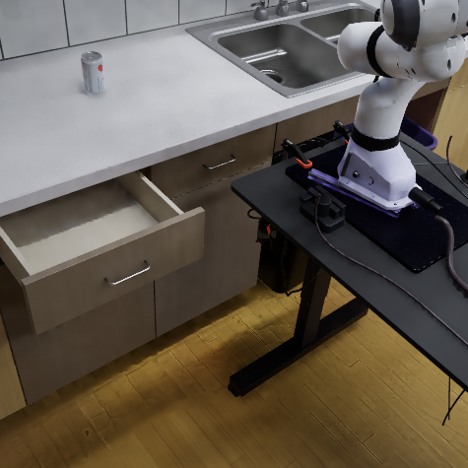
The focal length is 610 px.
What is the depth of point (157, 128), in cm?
159.8
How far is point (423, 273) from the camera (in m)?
1.361
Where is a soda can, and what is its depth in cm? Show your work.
Location: (97, 76)
Edge pixels: (91, 51), (94, 94)
Size in the image = √((94 - 91)² + (94 - 51)²) = 43 px
True size ≈ 11.4 cm
Depth = focal length × true size / size in the image = 610 × 11.4 / 43 = 161.7 cm
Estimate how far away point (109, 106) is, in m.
1.651
